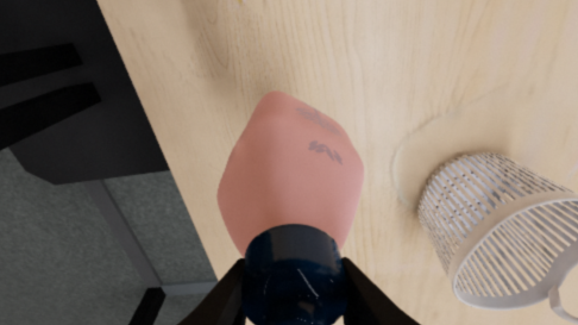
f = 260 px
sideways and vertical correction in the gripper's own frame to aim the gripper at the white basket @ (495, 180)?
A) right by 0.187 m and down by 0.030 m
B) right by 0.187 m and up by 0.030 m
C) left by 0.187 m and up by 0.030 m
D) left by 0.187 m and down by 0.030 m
A)
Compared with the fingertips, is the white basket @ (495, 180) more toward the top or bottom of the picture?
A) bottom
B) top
B)
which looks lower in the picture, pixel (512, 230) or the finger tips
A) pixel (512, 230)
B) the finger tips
B)
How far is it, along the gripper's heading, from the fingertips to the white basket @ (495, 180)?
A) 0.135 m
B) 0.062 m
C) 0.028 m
A)
